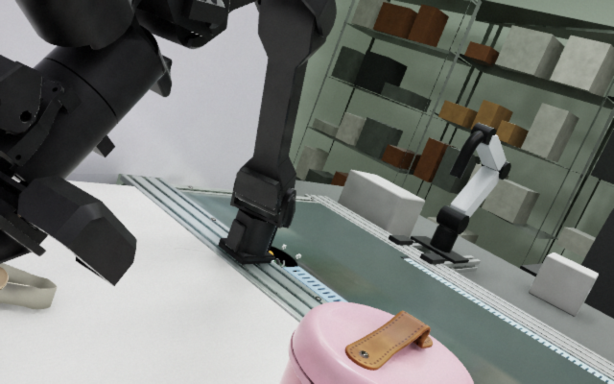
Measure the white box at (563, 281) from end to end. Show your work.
Actual size ≈ 13.1 cm
Opposite edges: (551, 305), (574, 262)
Size in pixels = √((574 − 551)² + (305 − 262)²) = 49 px
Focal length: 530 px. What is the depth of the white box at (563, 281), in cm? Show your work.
Distance = focal length × actual size ÷ size in pixels = 530 × 13.1 ÷ 49 = 141.7 cm
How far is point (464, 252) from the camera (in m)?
1.546
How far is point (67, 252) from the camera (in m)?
0.617
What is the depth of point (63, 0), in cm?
26.3
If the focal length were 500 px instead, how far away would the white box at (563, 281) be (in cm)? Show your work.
Distance = focal length × actual size ÷ size in pixels = 500 × 13.1 ÷ 49 = 133.7 cm
